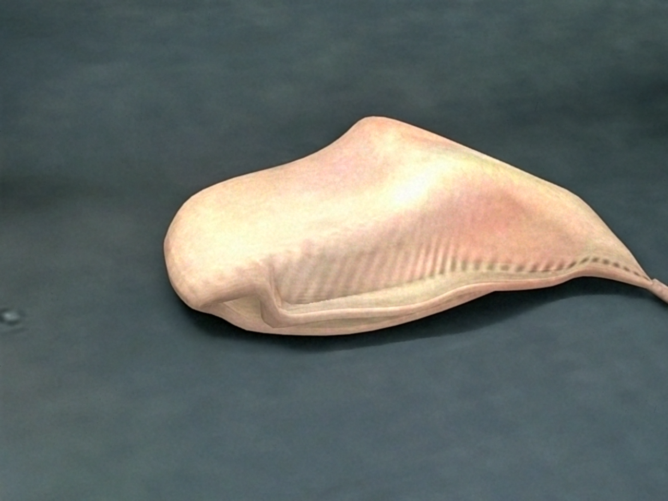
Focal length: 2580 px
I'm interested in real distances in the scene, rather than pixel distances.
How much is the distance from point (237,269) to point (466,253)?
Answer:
about 88mm
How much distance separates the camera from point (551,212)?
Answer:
about 960mm
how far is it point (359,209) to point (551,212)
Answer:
about 74mm
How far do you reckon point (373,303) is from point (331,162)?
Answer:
about 85mm
